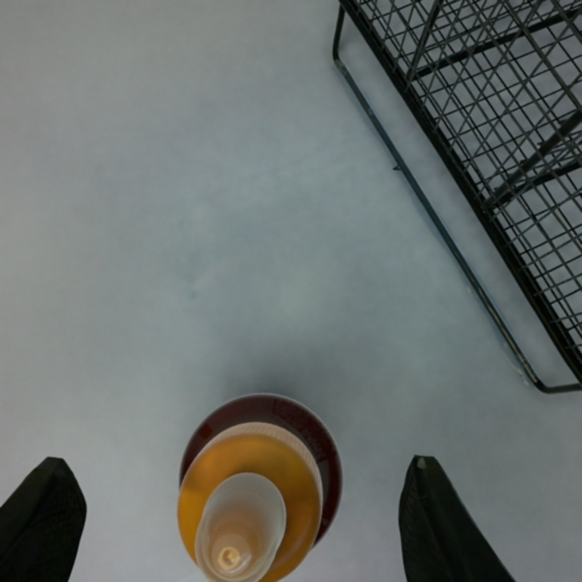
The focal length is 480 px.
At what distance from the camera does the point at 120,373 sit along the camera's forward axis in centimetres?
24.6

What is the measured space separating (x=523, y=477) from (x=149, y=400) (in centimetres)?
18.6

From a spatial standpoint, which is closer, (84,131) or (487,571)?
(487,571)

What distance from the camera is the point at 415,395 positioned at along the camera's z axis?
0.792 feet

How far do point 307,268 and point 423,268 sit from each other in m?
0.062

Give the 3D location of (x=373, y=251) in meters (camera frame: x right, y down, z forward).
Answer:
(0.045, -0.022, 0.261)

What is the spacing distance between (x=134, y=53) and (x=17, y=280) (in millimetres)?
154

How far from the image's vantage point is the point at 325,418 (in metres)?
0.239

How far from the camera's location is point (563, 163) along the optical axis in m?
0.274

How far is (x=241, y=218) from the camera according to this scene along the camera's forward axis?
267mm

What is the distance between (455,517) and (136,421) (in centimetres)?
18.7

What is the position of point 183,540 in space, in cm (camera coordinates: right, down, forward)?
(-2.1, 5.0, 9.6)

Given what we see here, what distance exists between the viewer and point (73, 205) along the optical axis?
27.0 cm

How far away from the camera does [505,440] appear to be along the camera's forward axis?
236 mm

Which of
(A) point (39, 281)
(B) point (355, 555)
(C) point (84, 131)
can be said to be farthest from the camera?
(C) point (84, 131)

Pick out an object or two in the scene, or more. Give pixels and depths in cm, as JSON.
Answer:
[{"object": "black wire rack", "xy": [422, 118], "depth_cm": 23.0}]

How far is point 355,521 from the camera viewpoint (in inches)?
8.93

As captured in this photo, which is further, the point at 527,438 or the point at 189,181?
the point at 189,181
